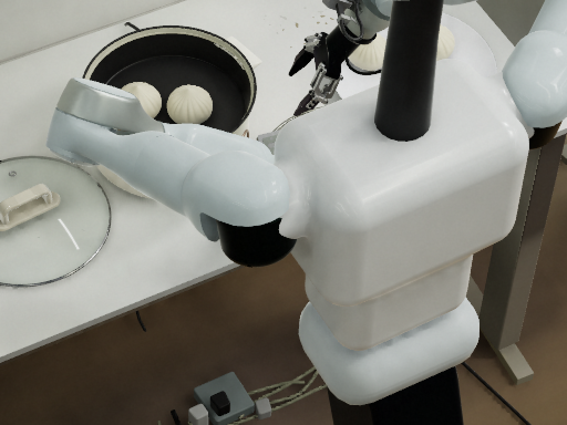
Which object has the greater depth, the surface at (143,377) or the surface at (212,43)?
the surface at (143,377)
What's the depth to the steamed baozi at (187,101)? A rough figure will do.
294 centimetres
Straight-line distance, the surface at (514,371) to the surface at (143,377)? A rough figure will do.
77 centimetres
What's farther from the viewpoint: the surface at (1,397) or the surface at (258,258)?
the surface at (1,397)
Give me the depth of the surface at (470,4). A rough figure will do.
330 centimetres
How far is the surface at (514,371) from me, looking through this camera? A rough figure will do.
363 centimetres
